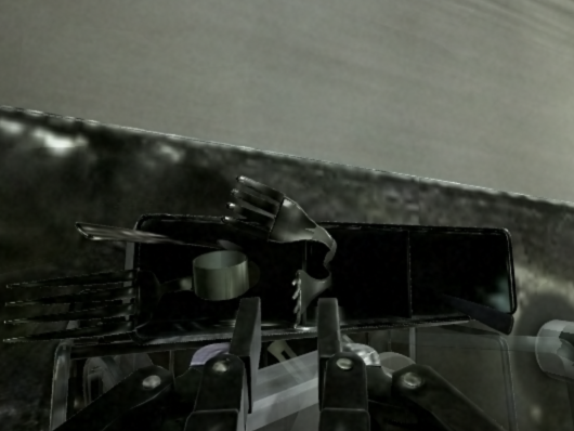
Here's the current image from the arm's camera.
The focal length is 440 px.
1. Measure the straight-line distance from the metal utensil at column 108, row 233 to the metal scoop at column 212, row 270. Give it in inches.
3.0 inches
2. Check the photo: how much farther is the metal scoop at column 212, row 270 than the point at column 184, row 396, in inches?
4.7 inches
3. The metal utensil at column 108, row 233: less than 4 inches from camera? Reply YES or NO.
NO
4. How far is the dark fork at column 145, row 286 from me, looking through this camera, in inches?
8.0 inches
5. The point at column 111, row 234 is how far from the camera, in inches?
7.1 inches
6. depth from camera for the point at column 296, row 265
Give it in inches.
10.0 inches
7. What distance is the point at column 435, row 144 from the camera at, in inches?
63.8 inches
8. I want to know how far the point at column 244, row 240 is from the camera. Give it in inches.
13.0 inches
